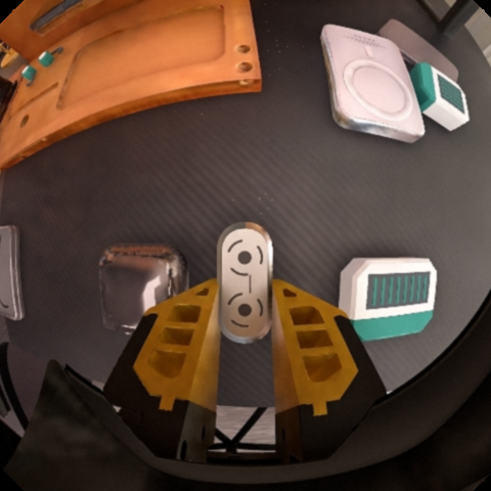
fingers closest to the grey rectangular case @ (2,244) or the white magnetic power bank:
The white magnetic power bank.
